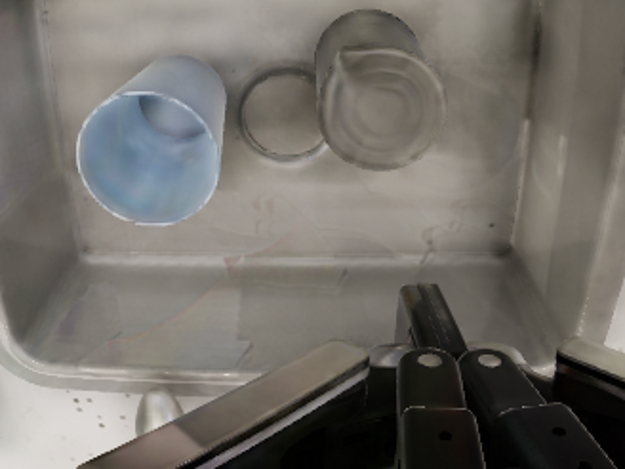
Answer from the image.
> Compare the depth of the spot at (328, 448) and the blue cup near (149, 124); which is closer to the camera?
spot at (328, 448)
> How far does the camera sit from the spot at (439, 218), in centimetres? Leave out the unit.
30.1
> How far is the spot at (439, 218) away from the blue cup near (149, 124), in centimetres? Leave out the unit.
13.5
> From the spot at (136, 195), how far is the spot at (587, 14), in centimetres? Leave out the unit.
17.7
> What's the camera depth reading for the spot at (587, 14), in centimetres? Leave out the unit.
21.7
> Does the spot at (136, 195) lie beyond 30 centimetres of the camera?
No
